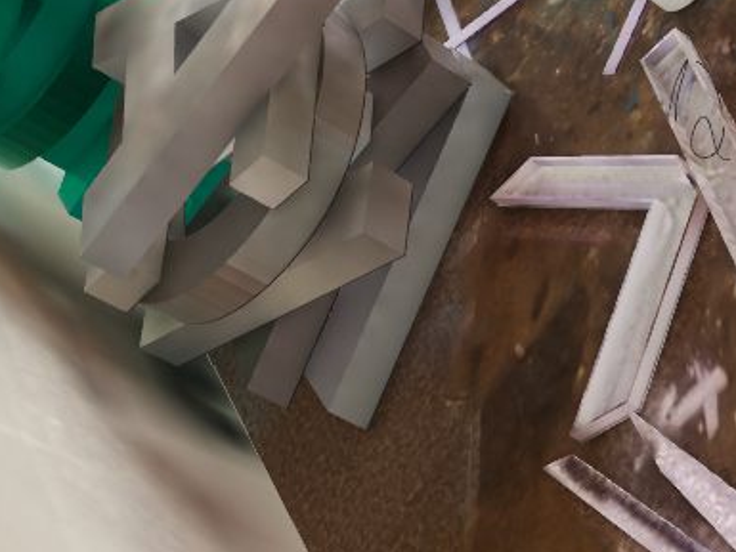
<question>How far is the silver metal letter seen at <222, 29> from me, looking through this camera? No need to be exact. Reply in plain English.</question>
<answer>Measured from the camera, the silver metal letter seen at <222, 29> is 1.6 metres away.</answer>
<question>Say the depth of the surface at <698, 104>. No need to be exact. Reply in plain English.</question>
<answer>The range from the camera to the surface at <698, 104> is 1.6 metres.</answer>
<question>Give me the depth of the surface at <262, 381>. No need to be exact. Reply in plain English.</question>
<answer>Relative to the camera, the surface at <262, 381> sits at a depth of 1.8 metres.</answer>
